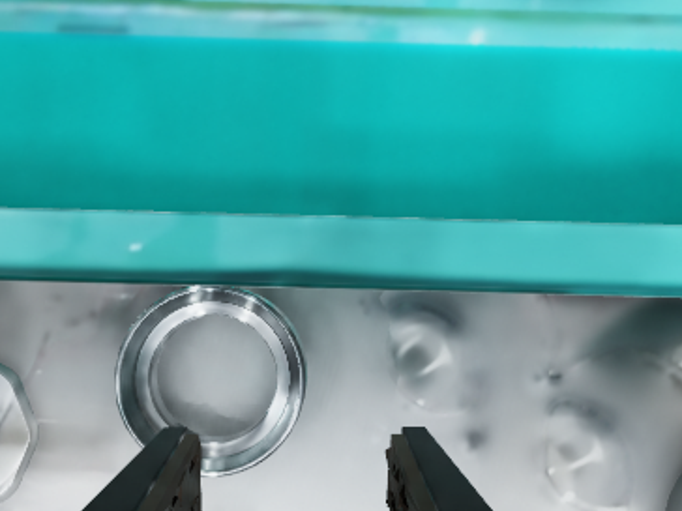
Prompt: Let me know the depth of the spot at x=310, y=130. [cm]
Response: around 35.0 cm

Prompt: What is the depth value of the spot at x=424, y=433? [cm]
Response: around 13.5 cm

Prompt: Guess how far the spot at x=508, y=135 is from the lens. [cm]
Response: around 35.4 cm

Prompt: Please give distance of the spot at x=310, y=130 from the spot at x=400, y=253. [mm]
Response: around 143 mm

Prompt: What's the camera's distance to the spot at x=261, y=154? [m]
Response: around 0.348 m

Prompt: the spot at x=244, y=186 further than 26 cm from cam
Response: yes

